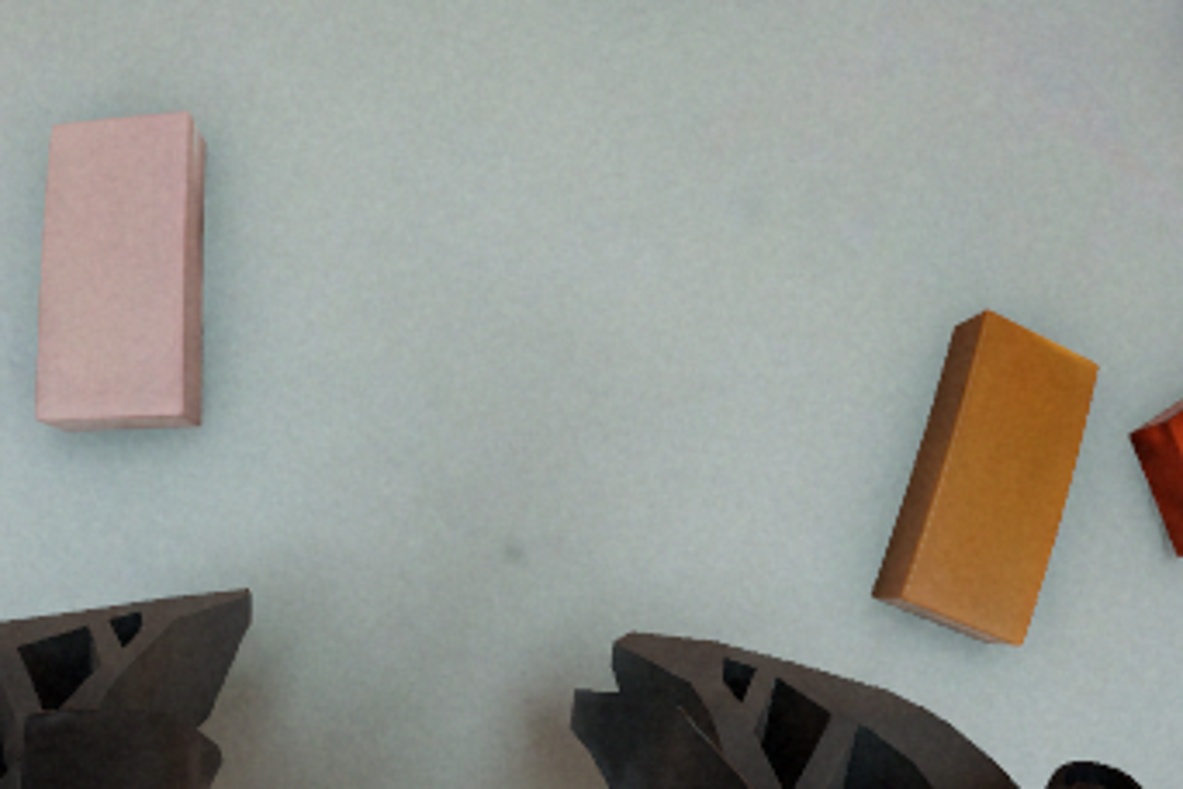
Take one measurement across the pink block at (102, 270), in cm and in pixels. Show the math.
Actual span ≈ 2.9 cm
Edges: (41, 269), (203, 273)
Span in pixels = √((203 − 41)² + (273 − 269)²) = 162 px
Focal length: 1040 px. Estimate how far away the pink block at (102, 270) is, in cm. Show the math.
Depth = focal length × actual span / span in pixels = 1040 × 2.9 / 162 = 18.6 cm
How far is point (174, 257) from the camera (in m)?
0.174
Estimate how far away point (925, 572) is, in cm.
16.4
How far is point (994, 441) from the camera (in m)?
0.168
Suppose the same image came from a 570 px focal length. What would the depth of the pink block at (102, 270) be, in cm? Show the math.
Depth = focal length × actual span / span in pixels = 570 × 2.9 / 162 = 10.2 cm
